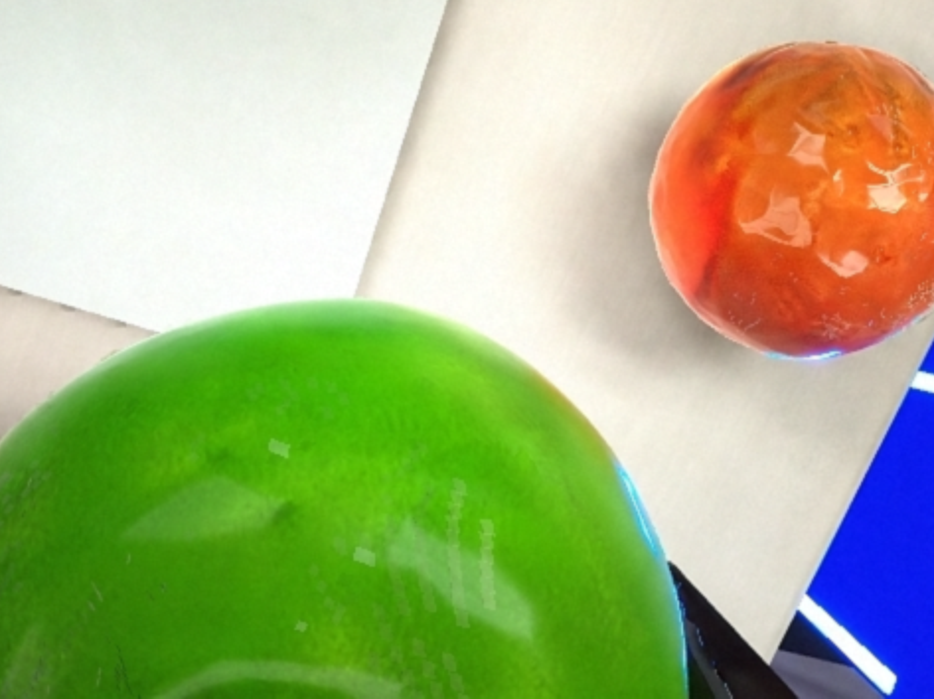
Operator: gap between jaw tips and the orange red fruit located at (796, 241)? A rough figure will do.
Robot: approx. 12 cm
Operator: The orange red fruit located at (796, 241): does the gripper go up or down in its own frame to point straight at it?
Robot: up
